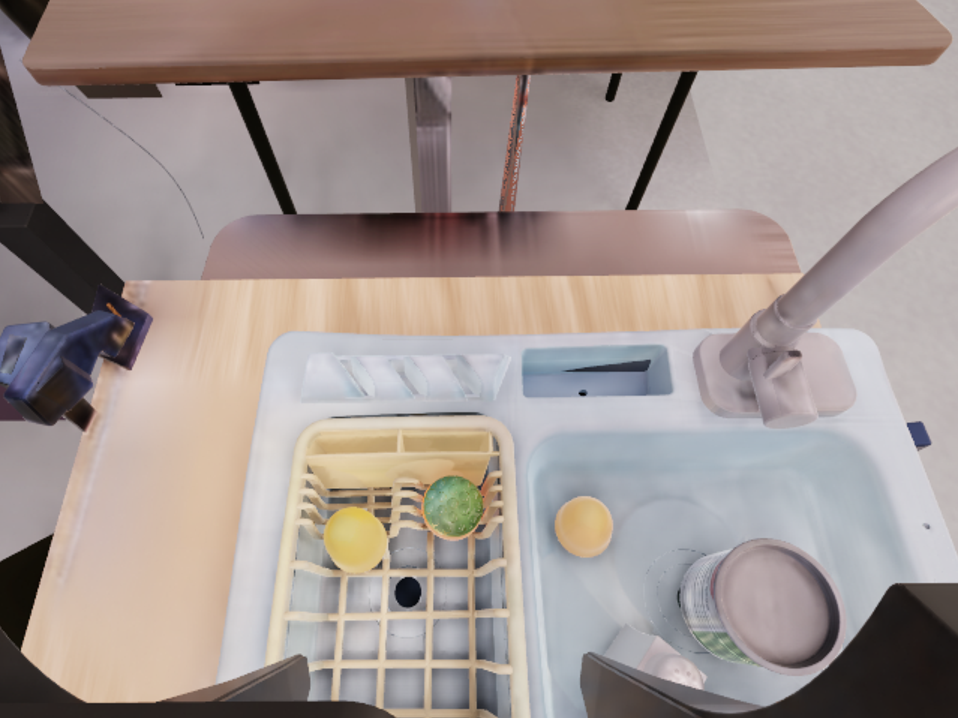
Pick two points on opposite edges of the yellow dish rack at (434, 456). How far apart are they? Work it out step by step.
Real size ≈ 12.9 cm
Edge pixels: (271, 610), (522, 606)
Size in the image = √((522 - 271)² + (610 - 606)²) = 251 px
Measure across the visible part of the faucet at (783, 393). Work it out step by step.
Real size ≈ 4.1 cm
Edge pixels: (773, 352), (792, 426)
Size in the image = √((792 - 773)² + (426 - 352)²) = 76 px
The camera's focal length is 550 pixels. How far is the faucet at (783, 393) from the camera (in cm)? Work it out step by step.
Distance from the camera = focal length · real size / size in the image = 550 · 4.1 / 76 = 29.7 cm
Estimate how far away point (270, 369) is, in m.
0.348
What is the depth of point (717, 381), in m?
0.330
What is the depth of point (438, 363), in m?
0.326
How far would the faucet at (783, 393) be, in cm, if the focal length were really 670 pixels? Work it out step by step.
Distance from the camera = focal length · real size / size in the image = 670 · 4.1 / 76 = 36.1 cm
